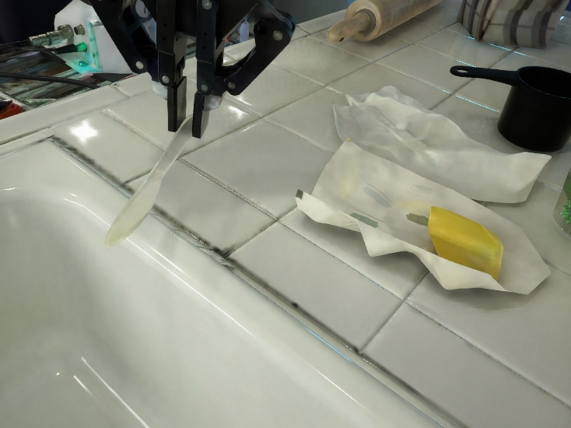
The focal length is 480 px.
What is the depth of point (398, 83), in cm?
58.3
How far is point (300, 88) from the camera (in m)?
0.545
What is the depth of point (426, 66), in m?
0.635
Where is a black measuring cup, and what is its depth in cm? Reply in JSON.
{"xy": [525, 119], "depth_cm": 46.9}
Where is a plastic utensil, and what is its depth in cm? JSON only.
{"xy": [137, 211], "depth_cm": 28.2}
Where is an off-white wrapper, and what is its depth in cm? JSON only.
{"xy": [384, 227], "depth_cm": 36.6}
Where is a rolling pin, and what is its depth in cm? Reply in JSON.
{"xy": [407, 1], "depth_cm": 70.5}
